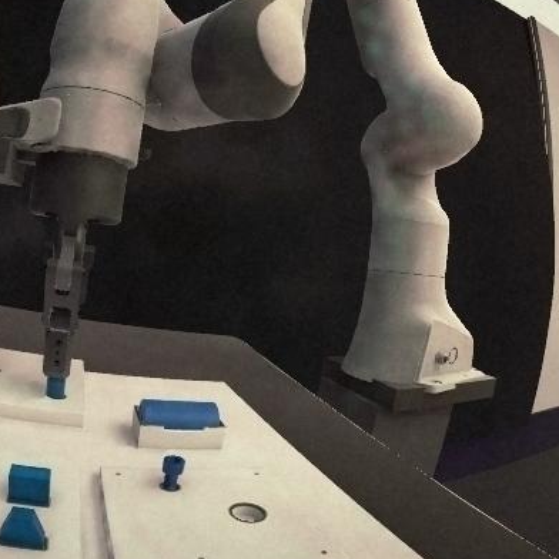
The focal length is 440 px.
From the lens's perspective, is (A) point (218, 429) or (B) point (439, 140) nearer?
(A) point (218, 429)

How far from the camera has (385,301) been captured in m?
0.558

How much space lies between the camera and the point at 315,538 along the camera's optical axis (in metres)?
0.209

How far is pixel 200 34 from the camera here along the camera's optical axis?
284mm

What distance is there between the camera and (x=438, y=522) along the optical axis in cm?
25.5

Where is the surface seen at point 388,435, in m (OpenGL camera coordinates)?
(0.144, -0.197, -0.525)

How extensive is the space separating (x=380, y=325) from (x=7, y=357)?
43.7 cm

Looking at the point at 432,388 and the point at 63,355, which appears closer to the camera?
the point at 63,355

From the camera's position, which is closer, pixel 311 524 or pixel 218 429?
pixel 311 524

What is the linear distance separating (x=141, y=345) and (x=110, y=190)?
0.397 metres

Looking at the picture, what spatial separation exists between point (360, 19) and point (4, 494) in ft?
2.195

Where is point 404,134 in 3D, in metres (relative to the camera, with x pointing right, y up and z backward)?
(0.164, 0.174, -0.519)

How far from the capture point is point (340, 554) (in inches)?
7.71

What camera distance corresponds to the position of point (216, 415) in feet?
1.066

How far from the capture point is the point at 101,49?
267 millimetres

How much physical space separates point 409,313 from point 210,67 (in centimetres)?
38.8

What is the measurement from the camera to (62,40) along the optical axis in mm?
263
